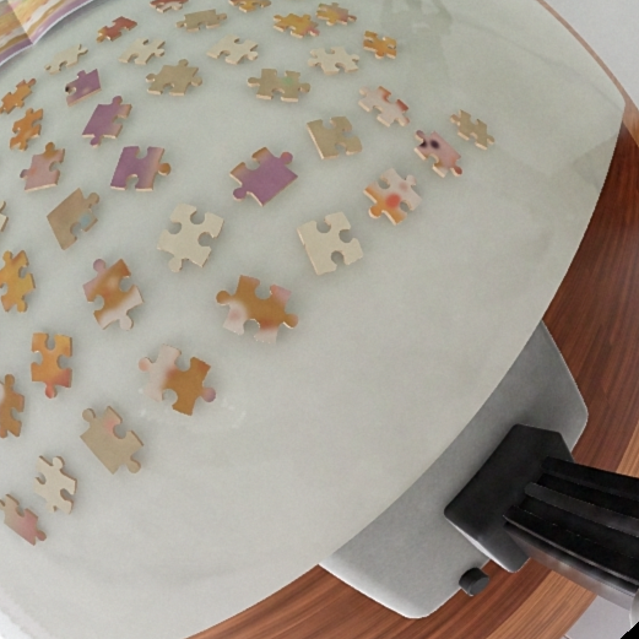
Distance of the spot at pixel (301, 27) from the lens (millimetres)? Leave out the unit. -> 114
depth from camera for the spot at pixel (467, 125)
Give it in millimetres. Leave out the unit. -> 126
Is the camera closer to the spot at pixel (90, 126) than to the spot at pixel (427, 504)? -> yes
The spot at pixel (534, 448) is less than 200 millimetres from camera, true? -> no
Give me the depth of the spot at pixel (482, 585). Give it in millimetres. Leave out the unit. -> 314
